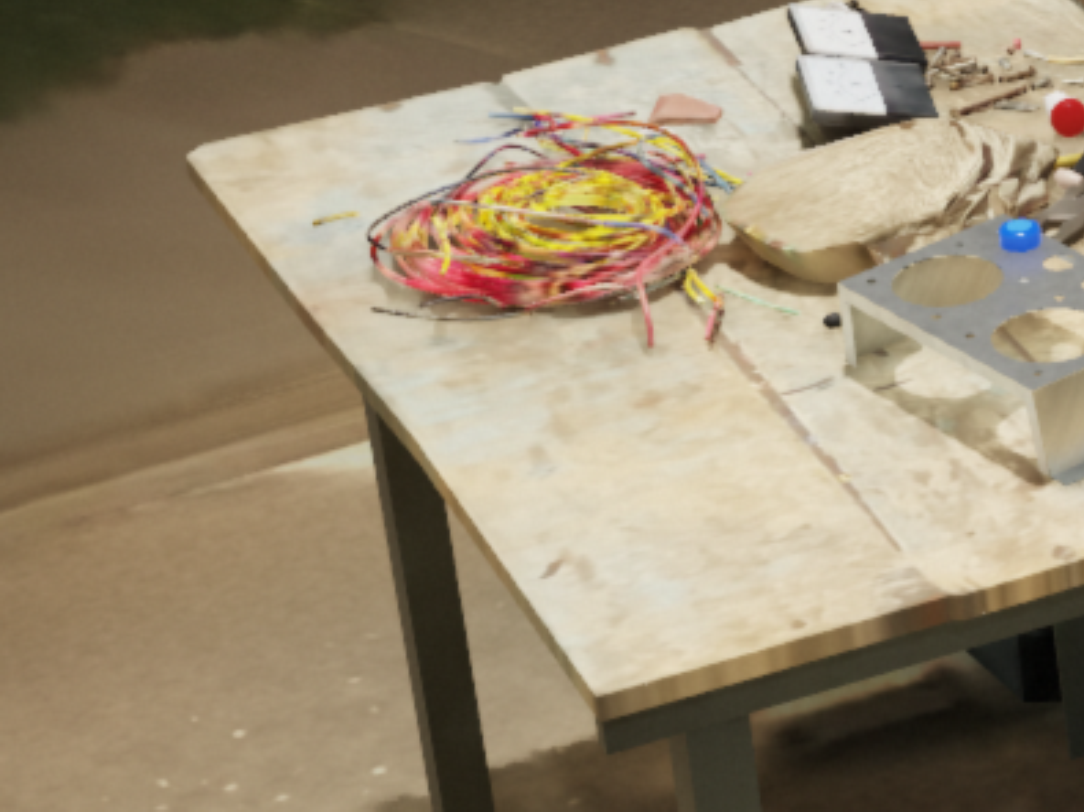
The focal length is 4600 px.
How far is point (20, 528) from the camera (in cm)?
437.7
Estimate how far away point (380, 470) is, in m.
3.40
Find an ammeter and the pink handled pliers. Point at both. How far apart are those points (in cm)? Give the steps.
Ammeter: at (863, 34), depth ≈ 330.8 cm
Pink handled pliers: at (1082, 190), depth ≈ 312.6 cm
Gap across the image ≈ 19.1 cm
Depth gap = 330.8 - 312.6 = 18.2 cm
Total distance = √(gap across the image² + depth gap²) = √(19.1² + 18.2²) = 26.4 cm
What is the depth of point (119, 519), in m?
4.37
